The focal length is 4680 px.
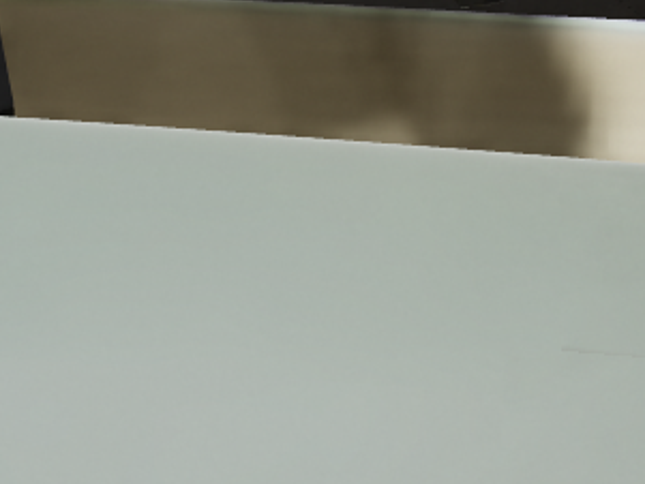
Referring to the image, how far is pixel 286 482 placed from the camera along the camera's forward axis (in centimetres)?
28.8

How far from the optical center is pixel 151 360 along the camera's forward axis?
29.3 centimetres

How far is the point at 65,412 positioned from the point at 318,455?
0.016 m

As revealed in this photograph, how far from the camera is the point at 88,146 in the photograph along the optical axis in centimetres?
31.2

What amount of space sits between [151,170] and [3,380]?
23 millimetres

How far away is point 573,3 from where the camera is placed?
1283mm

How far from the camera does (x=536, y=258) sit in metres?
0.301

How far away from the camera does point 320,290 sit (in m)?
0.297

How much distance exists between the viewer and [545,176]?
31.2 centimetres

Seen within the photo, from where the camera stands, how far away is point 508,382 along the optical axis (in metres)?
0.293

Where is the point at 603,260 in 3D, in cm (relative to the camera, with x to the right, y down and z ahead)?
(1.8, 0.1, 30.2)

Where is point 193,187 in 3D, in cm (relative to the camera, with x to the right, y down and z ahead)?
(-0.8, -0.4, 30.6)

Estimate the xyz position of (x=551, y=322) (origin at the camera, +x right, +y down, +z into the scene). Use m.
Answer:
(0.014, 0.005, 0.297)

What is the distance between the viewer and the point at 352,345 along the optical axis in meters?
0.294
